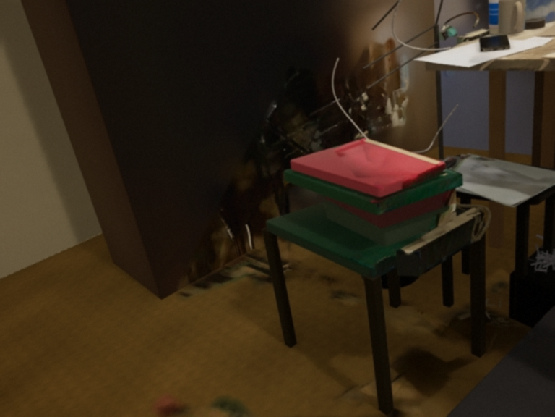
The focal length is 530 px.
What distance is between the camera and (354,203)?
1.16 m

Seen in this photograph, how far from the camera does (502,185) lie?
136.6cm

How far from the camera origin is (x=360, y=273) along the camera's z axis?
118.1cm

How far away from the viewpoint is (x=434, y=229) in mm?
1219

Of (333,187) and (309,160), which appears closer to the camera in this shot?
(333,187)

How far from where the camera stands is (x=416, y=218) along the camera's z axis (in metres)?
1.22

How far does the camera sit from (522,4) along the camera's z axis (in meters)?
1.49

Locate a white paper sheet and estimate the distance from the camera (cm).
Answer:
[460,56], 137.0 cm

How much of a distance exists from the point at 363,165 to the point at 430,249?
24.0cm

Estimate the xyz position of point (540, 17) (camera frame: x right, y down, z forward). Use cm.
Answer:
(78.5, -56.9, 157.0)

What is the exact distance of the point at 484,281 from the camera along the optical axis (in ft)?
4.42

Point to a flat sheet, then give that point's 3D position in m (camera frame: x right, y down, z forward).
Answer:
(521,179), at (0.642, -0.077, 1.382)

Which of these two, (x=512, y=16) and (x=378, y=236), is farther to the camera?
(x=512, y=16)

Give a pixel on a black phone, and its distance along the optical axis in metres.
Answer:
[504, 44], 1.367 metres

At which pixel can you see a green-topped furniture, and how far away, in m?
(373,260), 1.169 m

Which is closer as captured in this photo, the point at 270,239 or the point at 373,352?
the point at 373,352

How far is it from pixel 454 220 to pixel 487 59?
16.27 inches

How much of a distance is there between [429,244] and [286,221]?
404 mm

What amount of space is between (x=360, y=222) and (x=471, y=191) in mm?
332

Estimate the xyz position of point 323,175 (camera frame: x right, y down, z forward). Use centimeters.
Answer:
(10.8, -7.7, 123.1)

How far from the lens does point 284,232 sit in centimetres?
137.9
